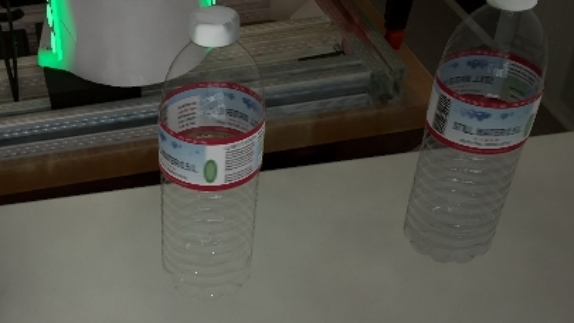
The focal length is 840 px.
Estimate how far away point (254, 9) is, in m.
0.95
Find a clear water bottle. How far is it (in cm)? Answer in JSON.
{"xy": [498, 77], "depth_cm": 48.9}
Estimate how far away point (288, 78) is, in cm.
80.0
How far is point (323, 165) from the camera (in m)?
0.69
